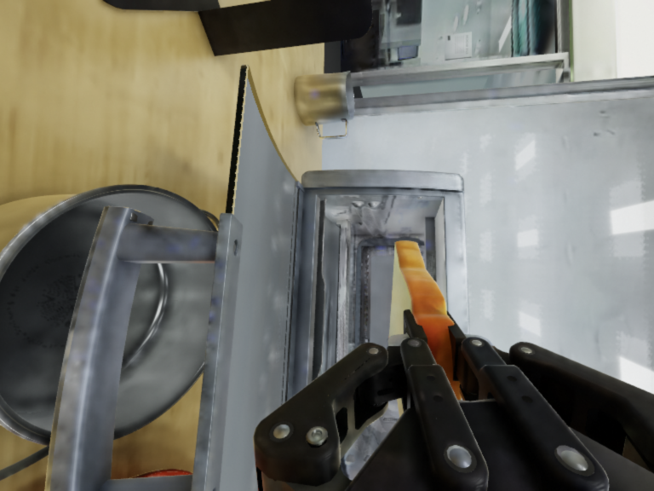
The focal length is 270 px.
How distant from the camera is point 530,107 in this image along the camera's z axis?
2.084ft

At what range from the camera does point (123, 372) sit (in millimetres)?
192

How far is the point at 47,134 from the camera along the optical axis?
0.164 metres

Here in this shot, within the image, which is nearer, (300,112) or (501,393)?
(501,393)

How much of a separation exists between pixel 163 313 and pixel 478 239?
68.6cm

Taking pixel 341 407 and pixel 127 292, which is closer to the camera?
pixel 341 407

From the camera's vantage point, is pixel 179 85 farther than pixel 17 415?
Yes

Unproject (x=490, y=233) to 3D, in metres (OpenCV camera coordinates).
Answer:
(0.437, -0.033, 0.650)

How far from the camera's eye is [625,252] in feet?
1.827

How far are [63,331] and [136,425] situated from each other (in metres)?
0.068

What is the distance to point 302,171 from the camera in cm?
48.0

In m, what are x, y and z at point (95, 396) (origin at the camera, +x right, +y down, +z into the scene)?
(-0.085, 0.057, 0.117)

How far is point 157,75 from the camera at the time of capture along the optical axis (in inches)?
8.77

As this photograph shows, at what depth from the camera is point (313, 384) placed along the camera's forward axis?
0.307 ft

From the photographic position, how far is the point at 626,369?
0.546 metres

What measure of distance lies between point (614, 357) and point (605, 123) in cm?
58.5

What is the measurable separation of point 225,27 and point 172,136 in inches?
4.53
